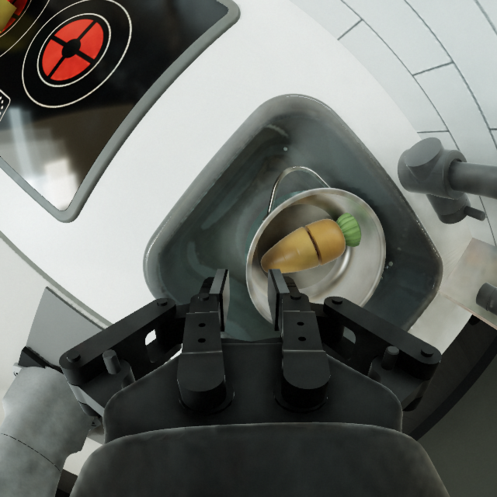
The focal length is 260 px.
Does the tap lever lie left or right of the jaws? right
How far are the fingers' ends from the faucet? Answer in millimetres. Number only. 140
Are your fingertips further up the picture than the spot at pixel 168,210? No.
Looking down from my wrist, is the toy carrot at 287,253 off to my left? No.
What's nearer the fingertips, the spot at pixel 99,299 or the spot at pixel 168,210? spot at pixel 168,210
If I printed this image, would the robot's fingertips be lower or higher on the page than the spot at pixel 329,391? Higher.
